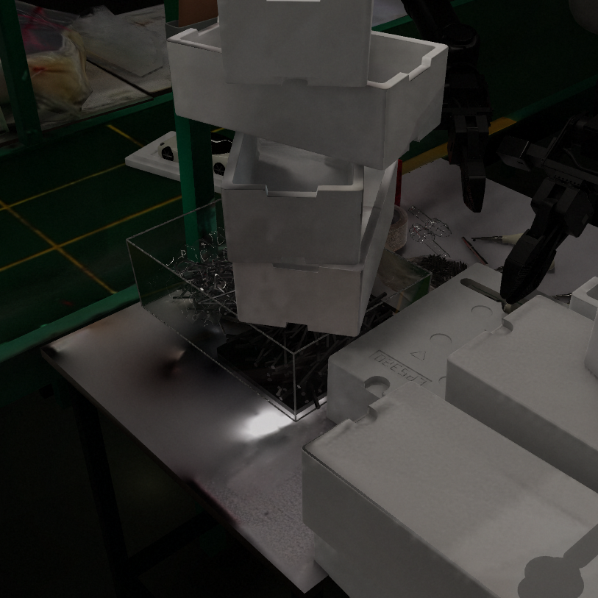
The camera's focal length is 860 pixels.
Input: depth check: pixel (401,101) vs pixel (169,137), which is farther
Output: pixel (169,137)
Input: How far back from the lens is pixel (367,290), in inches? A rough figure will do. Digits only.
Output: 45
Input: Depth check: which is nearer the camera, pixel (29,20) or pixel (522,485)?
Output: pixel (522,485)
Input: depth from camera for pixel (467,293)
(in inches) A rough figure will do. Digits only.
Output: 49
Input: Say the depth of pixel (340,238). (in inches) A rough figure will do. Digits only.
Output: 41
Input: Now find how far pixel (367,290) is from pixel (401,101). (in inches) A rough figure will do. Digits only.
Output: 10
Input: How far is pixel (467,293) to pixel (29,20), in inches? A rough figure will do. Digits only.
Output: 60
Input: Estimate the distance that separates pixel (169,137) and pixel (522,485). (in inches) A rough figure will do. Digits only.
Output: 51
